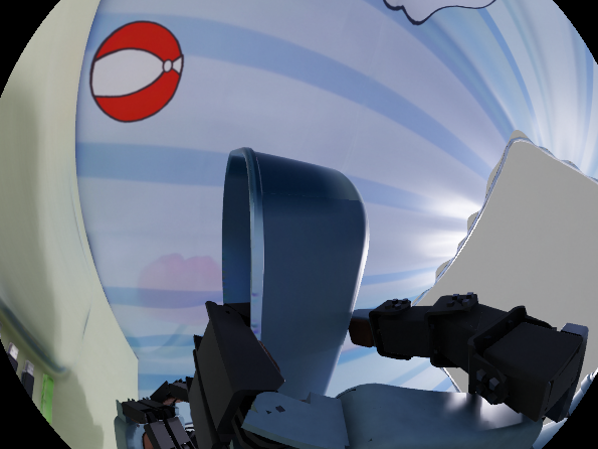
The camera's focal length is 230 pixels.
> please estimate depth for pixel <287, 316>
0.093 m
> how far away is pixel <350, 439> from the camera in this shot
0.035 m
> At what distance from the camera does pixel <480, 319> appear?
0.063 m
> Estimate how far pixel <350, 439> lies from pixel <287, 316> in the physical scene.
0.061 m
